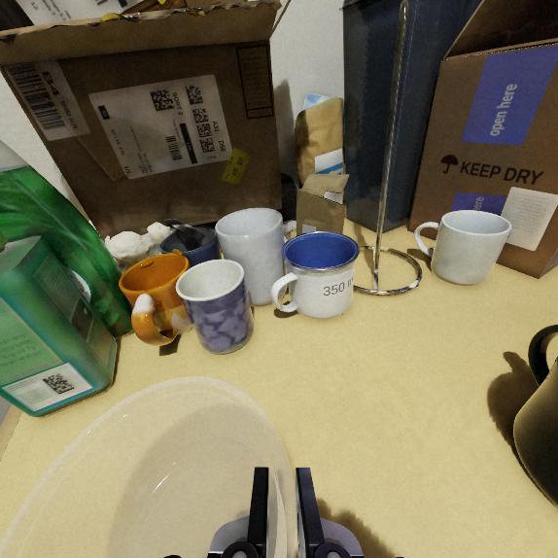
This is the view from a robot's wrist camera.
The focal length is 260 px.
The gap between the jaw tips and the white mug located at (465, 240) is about 35 centimetres.
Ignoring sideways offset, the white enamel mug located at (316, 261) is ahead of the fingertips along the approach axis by 27 centimetres.
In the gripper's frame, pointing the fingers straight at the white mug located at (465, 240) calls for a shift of 24 centimetres to the right and 15 centimetres up.
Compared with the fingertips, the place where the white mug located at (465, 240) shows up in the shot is higher.
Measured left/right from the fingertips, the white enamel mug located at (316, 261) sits 6 centimetres to the right.
